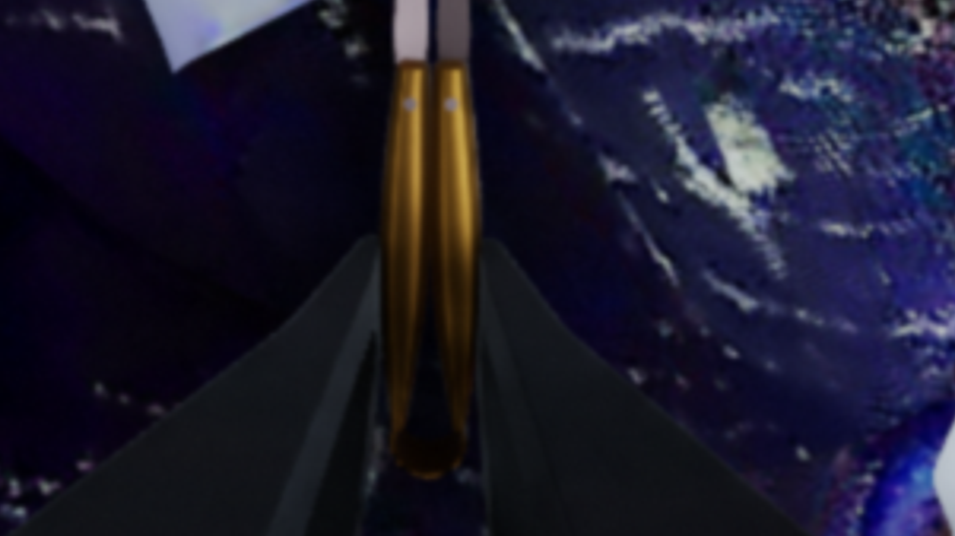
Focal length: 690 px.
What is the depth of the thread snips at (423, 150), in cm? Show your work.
Physical span ≈ 1.4 cm
Opposite edges: (383, 150), (475, 150)
Span in the image = 475 − 383 = 92 px
Distance from the camera = focal length × physical span / span in the image = 690 × 1.4 / 92 = 10.5 cm
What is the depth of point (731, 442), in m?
0.138
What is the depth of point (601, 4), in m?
0.114
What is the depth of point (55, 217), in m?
0.141
